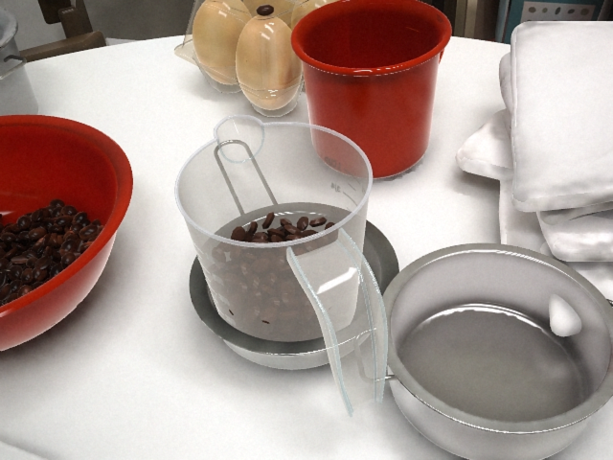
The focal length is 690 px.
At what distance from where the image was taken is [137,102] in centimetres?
50.6

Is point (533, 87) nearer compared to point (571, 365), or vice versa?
point (571, 365)

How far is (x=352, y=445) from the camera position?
0.292m

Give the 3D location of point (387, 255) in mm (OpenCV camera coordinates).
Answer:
(40, 12, 338)

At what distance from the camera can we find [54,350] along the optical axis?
1.113 feet

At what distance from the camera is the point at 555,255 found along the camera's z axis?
326mm

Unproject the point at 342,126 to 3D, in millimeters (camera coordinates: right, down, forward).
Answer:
(21, -59, 394)

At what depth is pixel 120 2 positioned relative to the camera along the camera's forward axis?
4.924 ft

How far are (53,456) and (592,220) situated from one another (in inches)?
10.70

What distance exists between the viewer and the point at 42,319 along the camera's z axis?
31.4 cm

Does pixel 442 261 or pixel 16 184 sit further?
pixel 16 184

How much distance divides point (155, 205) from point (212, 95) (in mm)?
125

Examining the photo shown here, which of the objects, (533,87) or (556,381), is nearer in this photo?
(556,381)

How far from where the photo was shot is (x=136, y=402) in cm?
31.4

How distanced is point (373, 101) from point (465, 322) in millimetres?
129

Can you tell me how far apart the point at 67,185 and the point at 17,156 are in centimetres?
3.4

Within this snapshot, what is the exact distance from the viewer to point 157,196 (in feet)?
1.387
